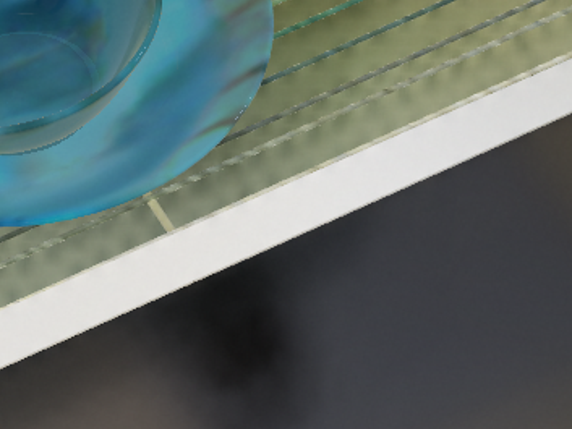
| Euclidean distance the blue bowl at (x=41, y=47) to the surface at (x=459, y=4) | 22.7 cm |
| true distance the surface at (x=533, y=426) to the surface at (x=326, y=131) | 35.9 cm |
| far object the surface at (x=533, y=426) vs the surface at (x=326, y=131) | the surface at (x=326, y=131) |
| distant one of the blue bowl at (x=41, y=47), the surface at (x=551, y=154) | the blue bowl at (x=41, y=47) |
